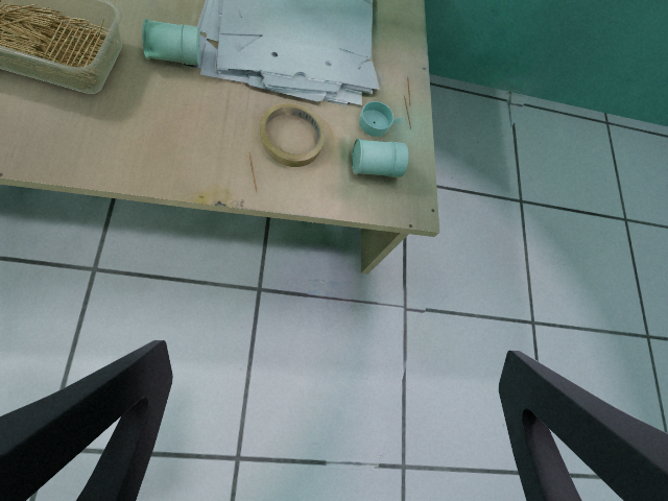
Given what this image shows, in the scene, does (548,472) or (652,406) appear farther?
(652,406)

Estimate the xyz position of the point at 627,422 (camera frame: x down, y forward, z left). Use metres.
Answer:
(0.030, 0.075, -0.051)

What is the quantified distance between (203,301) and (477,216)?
24.50 inches

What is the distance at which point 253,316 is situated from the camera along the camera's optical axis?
0.800 m

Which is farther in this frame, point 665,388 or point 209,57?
point 665,388

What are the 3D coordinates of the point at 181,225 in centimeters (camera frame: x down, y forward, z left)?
(-4.7, 82.7, 29.3)

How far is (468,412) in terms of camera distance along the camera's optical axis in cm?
82.8

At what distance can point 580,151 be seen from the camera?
1121mm

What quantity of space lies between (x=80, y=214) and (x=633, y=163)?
1.320 meters

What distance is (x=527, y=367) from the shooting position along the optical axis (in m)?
0.100

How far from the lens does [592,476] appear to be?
84.0 cm

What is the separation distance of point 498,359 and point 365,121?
0.561m

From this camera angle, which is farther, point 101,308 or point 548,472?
point 101,308

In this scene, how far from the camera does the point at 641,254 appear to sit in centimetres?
105.2

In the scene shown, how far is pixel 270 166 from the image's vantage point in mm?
589

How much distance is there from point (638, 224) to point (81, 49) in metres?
1.221

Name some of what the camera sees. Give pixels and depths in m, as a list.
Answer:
- flat white cardboard sheet (297,82): 0.626 m
- light turquoise holder (366,163): 0.579 m

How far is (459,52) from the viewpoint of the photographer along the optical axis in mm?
1027
